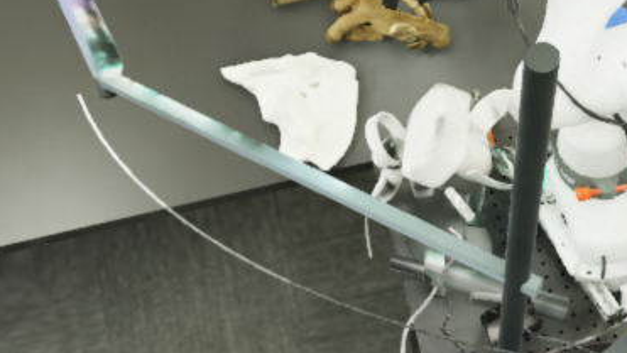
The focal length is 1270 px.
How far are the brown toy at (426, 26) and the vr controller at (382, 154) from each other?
0.49 m

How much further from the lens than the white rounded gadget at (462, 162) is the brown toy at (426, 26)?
0.49 m

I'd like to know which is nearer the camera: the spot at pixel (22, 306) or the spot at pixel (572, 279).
the spot at pixel (572, 279)

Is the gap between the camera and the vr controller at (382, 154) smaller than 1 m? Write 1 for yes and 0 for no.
0

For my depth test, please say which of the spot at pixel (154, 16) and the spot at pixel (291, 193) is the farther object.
the spot at pixel (291, 193)

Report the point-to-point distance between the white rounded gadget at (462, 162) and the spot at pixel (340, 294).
1.14 m

